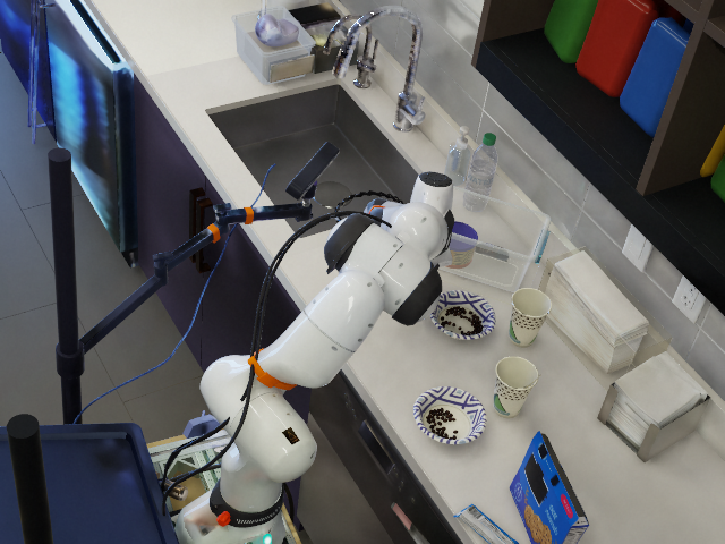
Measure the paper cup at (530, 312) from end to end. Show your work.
True span ~ 13.0 cm
Edge pixels: (528, 346), (532, 288)
Apparent span = sqrt((532 - 528)**2 + (346 - 288)**2) = 58 px
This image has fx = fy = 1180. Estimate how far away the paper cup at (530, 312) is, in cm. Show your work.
Depth = focal length * true span / apparent span = 1180 * 13.0 / 58 = 264.5 cm
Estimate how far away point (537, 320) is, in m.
2.53
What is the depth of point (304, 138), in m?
3.31
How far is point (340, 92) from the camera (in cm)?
329.4
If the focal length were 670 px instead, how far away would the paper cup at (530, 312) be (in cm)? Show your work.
Depth = focal length * true span / apparent span = 670 * 13.0 / 58 = 150.2 cm
